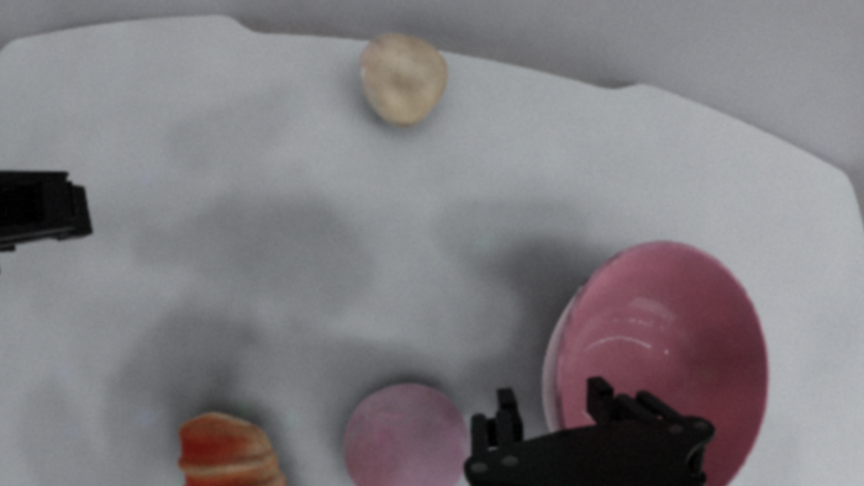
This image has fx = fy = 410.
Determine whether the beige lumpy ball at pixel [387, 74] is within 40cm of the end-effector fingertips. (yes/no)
yes
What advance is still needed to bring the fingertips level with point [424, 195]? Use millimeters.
It's 89mm.
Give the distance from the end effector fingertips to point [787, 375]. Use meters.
Roughly 0.270m.
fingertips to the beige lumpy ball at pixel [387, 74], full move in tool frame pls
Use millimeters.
It's 88mm to the left, 179mm up and 61mm forward in the gripper's frame.
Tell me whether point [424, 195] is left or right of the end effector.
Hmm, left.
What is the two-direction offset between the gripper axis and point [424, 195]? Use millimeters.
The in-plane displacement from the gripper axis to point [424, 195] amounts to 65mm to the left and 105mm up.
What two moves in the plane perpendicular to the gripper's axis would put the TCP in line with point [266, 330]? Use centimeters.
The in-plane displacement from the gripper axis to point [266, 330] amounts to 15.9cm to the left and 2.4cm up.
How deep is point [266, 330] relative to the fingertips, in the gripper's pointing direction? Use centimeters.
4.3cm more.
